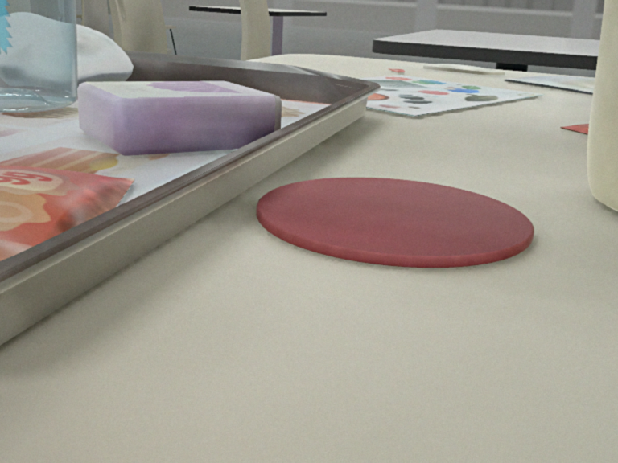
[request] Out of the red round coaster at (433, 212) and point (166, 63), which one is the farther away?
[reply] point (166, 63)
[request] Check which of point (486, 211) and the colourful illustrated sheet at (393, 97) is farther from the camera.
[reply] the colourful illustrated sheet at (393, 97)
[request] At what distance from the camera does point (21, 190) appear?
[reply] 20.0 centimetres
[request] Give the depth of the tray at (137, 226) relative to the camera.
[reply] 18.4 centimetres
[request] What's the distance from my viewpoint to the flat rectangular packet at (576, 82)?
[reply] 67.8 centimetres
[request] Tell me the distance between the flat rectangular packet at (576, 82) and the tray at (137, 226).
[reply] 59.1 centimetres
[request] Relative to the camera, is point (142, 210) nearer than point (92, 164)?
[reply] yes
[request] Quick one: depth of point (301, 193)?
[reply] 25.5 centimetres
